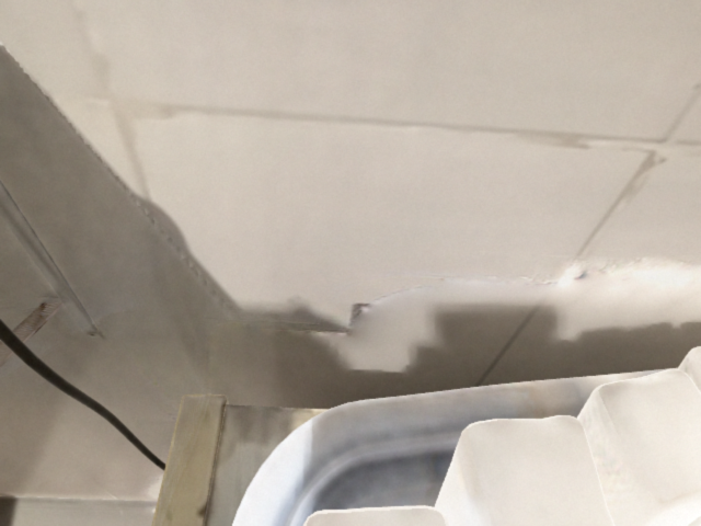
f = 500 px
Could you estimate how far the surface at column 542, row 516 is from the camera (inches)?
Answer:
5.7 inches.
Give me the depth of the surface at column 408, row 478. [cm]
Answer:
20.9 centimetres.
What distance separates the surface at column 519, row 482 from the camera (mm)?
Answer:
147 millimetres.
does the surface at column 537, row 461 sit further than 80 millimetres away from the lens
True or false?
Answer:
True.
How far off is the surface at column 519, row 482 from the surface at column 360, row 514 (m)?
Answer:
0.048 metres.
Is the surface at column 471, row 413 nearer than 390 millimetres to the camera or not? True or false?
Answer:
True.
